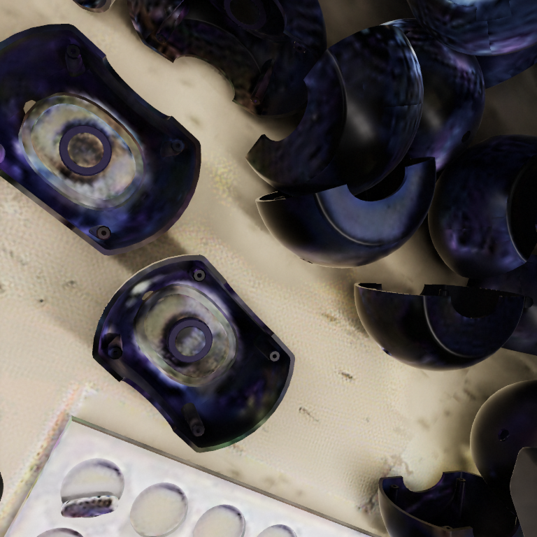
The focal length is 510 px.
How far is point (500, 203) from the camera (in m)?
0.246
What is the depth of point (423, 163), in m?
0.223
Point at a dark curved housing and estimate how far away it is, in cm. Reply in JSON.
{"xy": [359, 86], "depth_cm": 18.6}
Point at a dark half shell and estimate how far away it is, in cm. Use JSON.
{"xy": [213, 359], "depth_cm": 24.0}
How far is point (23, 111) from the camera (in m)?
0.205
